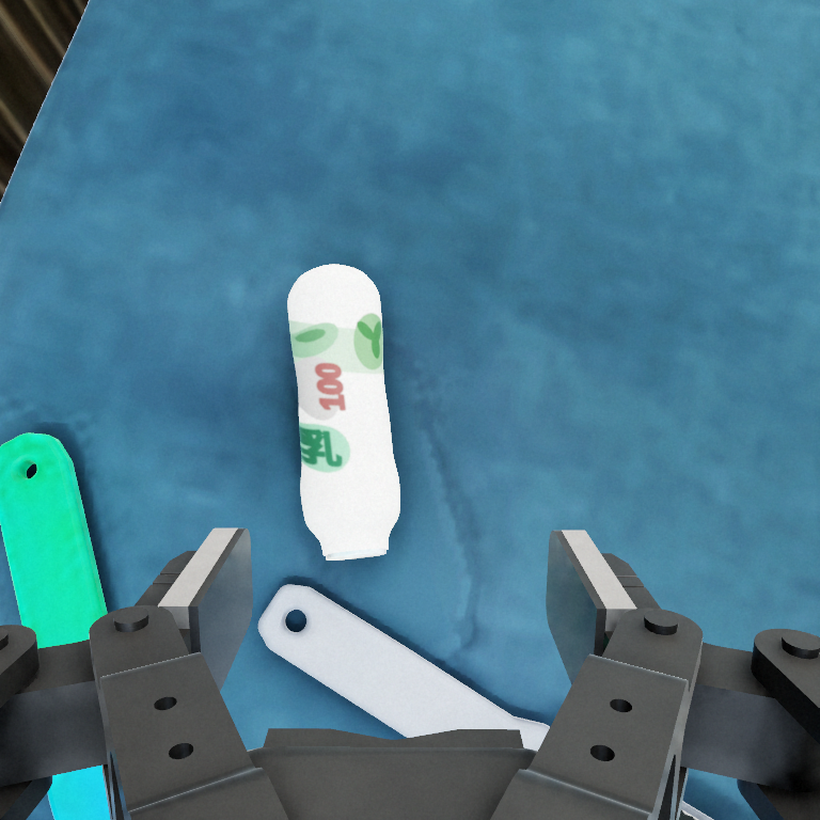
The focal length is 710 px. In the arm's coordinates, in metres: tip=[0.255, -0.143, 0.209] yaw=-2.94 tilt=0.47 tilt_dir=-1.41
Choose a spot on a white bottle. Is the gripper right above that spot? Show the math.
White bottle: at (350, 421)
Going straight down, the gripper lands at: (396, 582)
Error right in the image ≈ -0.016 m
Error up in the image ≈ 0.054 m
Image right, in the arm's axes = (cos(yaw), sin(yaw)) = (cos(-2.94), sin(-2.94)) = (-0.980, -0.200)
Image up, in the arm's axes = (-sin(yaw), cos(yaw)) = (0.200, -0.980)
Move = error right × image right + error up × image up = -0.016 × (-0.980, -0.200) + 0.054 × (0.200, -0.980) = (0.026, -0.050) m
New position = tip + move = (0.255, -0.143) + (0.026, -0.050) = (0.281, -0.193) m
Length of the move = √(0.026² + (-0.050)²) = 0.056 m
Lined up (within 0.02 m)? 0.056 ≥ 0.02, so no
